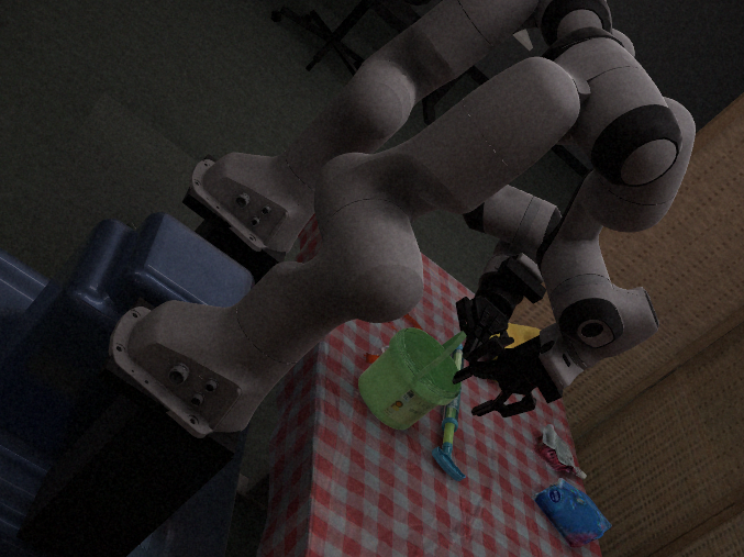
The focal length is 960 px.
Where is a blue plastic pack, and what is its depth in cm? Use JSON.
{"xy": [588, 520], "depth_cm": 178.0}
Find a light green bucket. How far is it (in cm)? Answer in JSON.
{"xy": [400, 387], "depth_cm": 157.5}
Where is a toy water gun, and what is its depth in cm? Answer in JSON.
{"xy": [450, 430], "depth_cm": 171.4}
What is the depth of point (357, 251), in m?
1.085
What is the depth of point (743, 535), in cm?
196.5
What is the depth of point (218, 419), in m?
1.248
